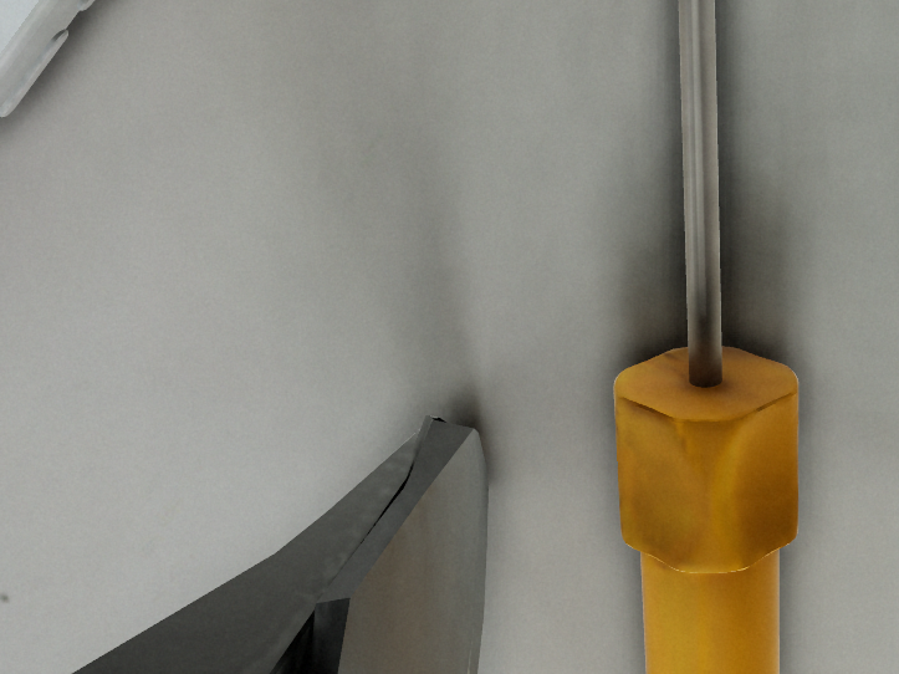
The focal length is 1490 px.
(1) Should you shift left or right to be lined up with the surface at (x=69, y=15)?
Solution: Left
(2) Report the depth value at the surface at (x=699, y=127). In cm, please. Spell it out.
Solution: Thirteen centimetres
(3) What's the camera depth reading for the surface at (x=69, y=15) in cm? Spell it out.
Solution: Thirteen centimetres
